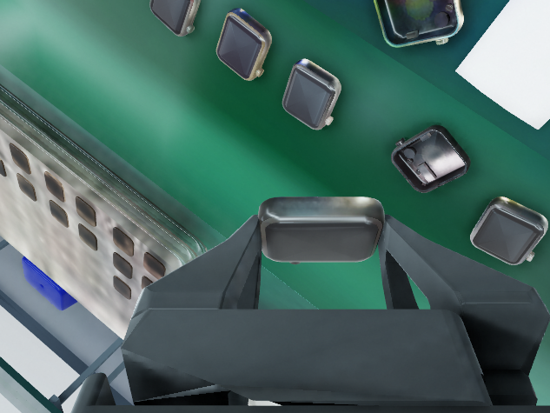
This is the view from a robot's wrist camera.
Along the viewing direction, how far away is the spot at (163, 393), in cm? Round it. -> 10 cm.
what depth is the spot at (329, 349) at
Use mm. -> 97 mm.
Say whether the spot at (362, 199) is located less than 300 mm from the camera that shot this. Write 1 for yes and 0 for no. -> 1
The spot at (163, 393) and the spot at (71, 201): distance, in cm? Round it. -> 54 cm.
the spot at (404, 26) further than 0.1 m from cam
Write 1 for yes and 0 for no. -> 1
